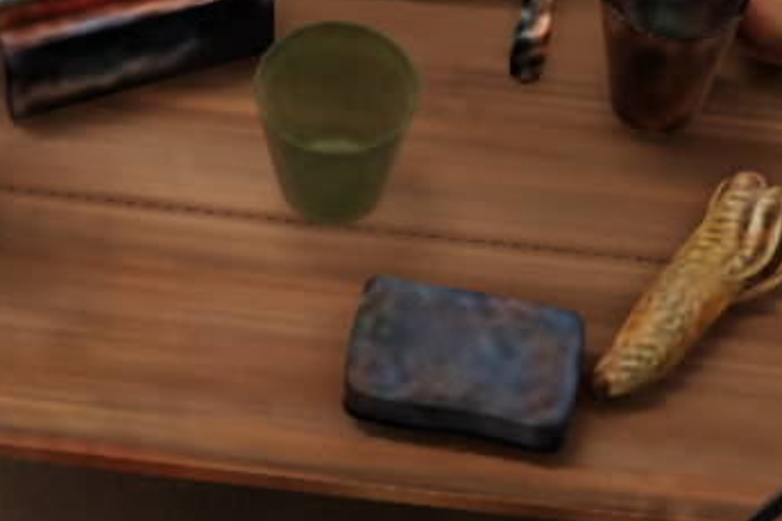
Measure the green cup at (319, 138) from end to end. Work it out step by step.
Actual size ≈ 10.0 cm
Endpoints: (295, 212), (358, 22)
Size in pixels = √((358 − 295)² + (212 − 22)²) = 200 px
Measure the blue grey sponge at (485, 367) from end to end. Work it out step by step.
Actual size ≈ 10.9 cm
Endpoints: (349, 344), (577, 384)
Size in pixels = √((577 − 349)² + (384 − 344)²) = 231 px
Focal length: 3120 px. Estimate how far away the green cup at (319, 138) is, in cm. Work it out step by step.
Depth = focal length × actual size / size in pixels = 3120 × 10.0 / 200 = 156.0 cm
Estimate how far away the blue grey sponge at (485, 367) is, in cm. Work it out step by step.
Depth = focal length × actual size / size in pixels = 3120 × 10.9 / 231 = 147.2 cm
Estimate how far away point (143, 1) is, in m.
1.540
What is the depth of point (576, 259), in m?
1.535
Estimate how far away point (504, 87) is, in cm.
159.4
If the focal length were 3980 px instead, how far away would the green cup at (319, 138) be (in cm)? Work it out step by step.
Depth = focal length × actual size / size in pixels = 3980 × 10.0 / 200 = 199.0 cm
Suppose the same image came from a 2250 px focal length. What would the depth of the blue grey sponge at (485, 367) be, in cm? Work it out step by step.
Depth = focal length × actual size / size in pixels = 2250 × 10.9 / 231 = 106.2 cm
